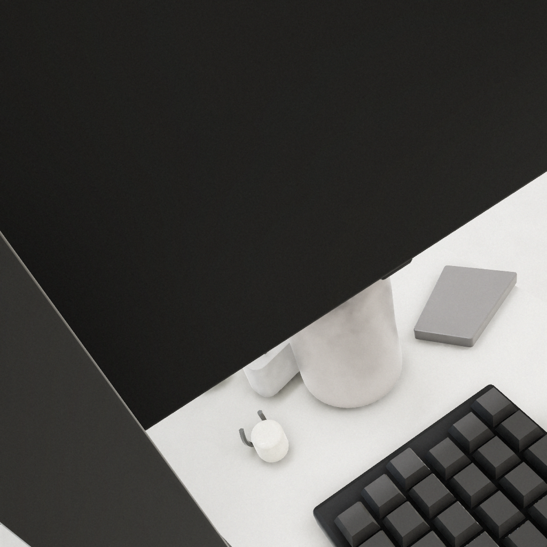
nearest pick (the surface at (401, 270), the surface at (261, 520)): The surface at (261, 520)
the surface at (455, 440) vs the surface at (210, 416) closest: The surface at (455, 440)
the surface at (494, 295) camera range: 42.9 cm
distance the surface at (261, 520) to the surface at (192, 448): 7.0 cm
